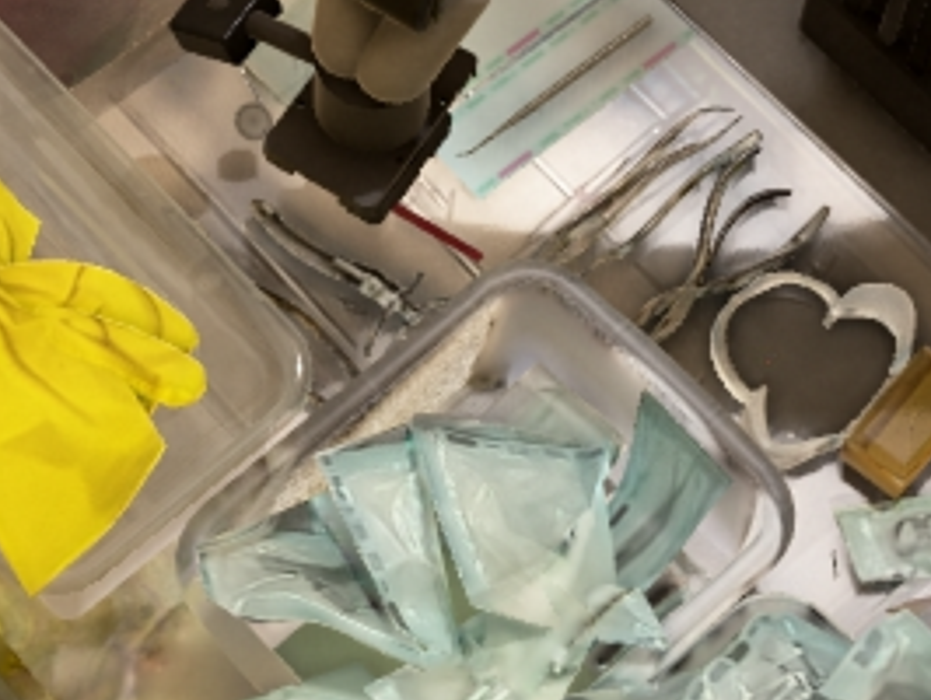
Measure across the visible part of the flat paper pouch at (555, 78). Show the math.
True size ≈ 4.8 cm
Endpoints: (533, 49), (585, 118)
Size in the image = √((585 - 533)² + (118 - 49)²) = 86 px
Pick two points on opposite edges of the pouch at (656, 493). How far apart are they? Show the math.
True size ≈ 4.7 cm
Endpoints: (619, 482), (710, 510)
Size in the image = √((710 - 619)² + (510 - 482)²) = 95 px
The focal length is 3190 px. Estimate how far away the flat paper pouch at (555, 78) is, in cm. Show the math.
Depth = focal length × true size / size in the image = 3190 × 4.8 / 86 = 178.0 cm
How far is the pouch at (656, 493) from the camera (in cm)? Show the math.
Depth = focal length × true size / size in the image = 3190 × 4.7 / 95 = 157.8 cm
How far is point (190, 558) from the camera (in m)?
1.522
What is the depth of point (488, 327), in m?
1.598
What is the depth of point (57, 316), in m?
1.502
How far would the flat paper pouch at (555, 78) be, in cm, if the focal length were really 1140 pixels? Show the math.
Depth = focal length × true size / size in the image = 1140 × 4.8 / 86 = 63.6 cm
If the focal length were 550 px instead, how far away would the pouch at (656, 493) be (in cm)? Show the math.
Depth = focal length × true size / size in the image = 550 × 4.7 / 95 = 27.2 cm
